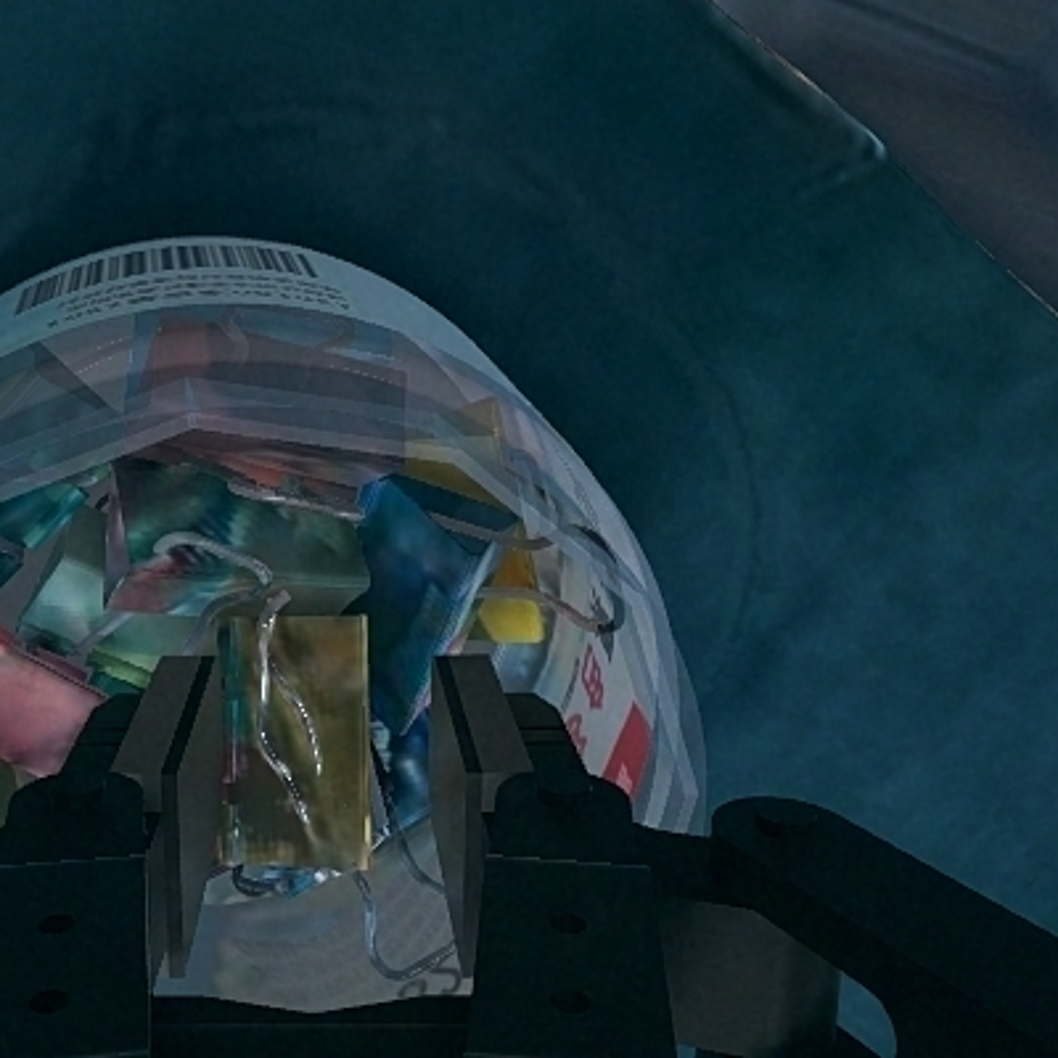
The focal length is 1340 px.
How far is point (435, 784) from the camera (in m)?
0.160
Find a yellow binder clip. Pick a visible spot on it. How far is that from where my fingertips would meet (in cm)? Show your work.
Where the fingertips would meet: at (324, 750), depth ~ 16.0 cm
Yellow binder clip: at (286, 678), depth ~ 17.2 cm
Ahead = object depth - fingertip depth = 17.2 - 16.0 = 1.2 cm
Right of the fingertips ~ -0.5 cm
Down from the fingertips ~ -0.7 cm
Total distance = sqrt(ahead**2 + right**2 + down**2) = sqrt(1.2**2 + (-0.5)**2 + (-0.7)**2) = 1.5 cm
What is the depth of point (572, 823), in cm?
11.5
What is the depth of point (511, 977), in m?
0.084
